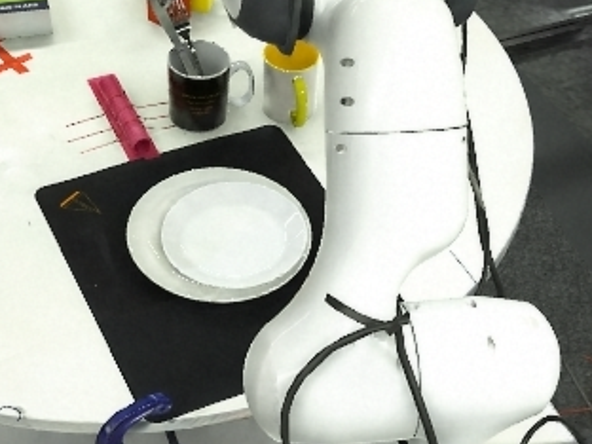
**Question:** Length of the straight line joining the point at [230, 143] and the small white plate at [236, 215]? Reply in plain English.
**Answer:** 17 cm

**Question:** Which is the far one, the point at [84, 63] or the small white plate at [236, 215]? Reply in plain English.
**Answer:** The point at [84, 63] is the farther one.

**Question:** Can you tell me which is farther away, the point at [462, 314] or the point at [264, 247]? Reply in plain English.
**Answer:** The point at [264, 247] is farther.

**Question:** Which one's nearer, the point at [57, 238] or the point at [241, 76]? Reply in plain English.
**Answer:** I'd say the point at [57, 238].

